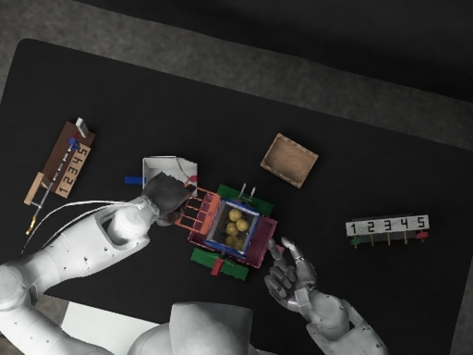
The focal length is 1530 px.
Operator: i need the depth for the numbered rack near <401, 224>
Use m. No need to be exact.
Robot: The numbered rack near <401, 224> lies at roughly 3.6 meters from the camera.
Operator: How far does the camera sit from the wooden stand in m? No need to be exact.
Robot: Seen from the camera, the wooden stand lies at a depth of 3.7 meters.
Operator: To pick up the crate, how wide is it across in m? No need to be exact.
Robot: The crate is roughly 0.1 meters across.
